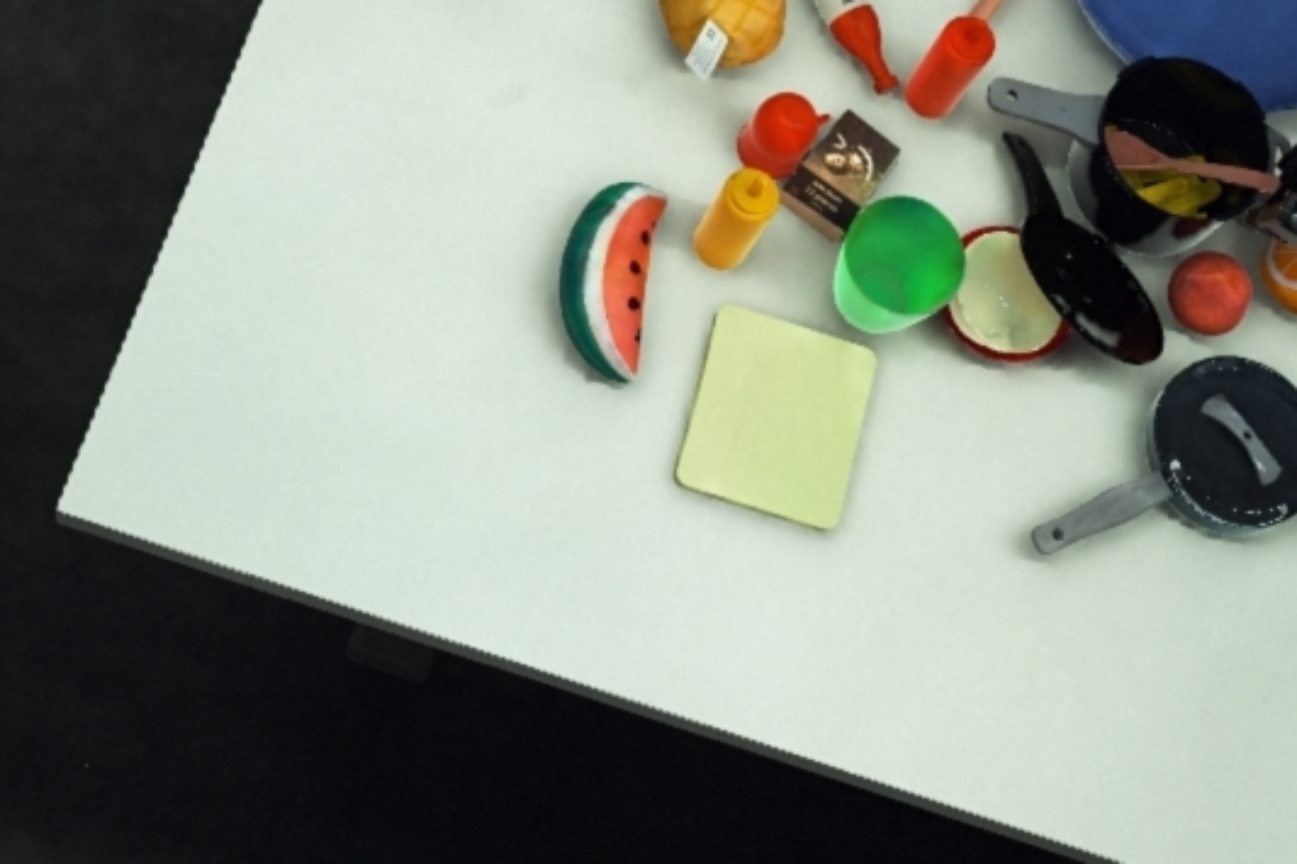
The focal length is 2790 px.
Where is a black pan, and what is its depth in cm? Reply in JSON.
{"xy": [1096, 305], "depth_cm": 177.7}
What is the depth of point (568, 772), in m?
2.406
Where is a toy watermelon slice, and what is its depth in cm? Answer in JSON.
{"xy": [607, 300], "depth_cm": 169.7}
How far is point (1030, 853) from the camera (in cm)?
246.4
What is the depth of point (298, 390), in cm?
168.4
